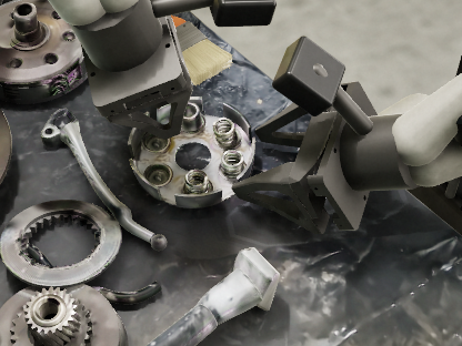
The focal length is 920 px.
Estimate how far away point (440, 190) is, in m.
1.334
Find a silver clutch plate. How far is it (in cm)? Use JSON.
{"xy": [224, 192], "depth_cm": 76.7}
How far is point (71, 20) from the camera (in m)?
0.611
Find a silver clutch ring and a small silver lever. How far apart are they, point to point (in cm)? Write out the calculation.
Silver clutch ring: pixel (103, 227), depth ≈ 73.9 cm
Small silver lever: pixel (52, 133), depth ≈ 79.9 cm
Gap in the image plane ≈ 9.2 cm
Depth gap = 79.9 - 73.9 = 6.0 cm
Total distance = √(gap in the image plane² + depth gap²) = √(9.2² + 6.0²) = 11.0 cm
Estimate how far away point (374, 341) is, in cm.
68.3
